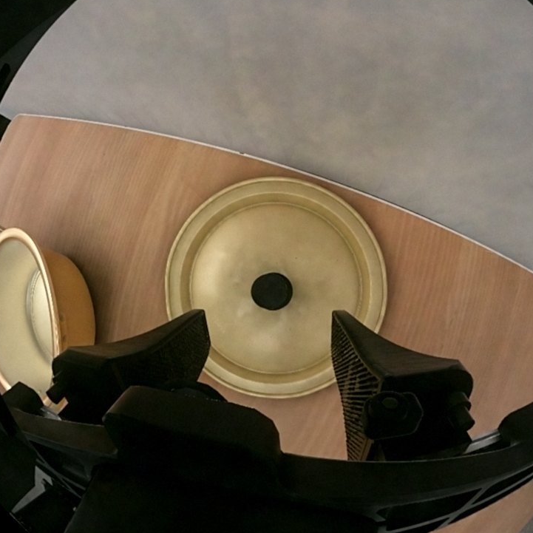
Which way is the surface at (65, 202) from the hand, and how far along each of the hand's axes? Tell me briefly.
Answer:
The fingertips need to go 236 millimeters left, 61 millimeters up and 109 millimeters forward.
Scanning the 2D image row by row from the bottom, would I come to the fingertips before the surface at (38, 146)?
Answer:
Yes.
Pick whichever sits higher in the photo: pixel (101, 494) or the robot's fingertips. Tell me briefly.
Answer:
In the photo, the robot's fingertips appear higher than pixel (101, 494).
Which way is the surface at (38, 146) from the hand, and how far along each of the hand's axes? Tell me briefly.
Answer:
The fingertips need to go 338 millimeters left, 145 millimeters up and 143 millimeters forward.
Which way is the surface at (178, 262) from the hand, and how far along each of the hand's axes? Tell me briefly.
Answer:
The fingertips need to go 77 millimeters left, 6 millimeters up and 75 millimeters forward.
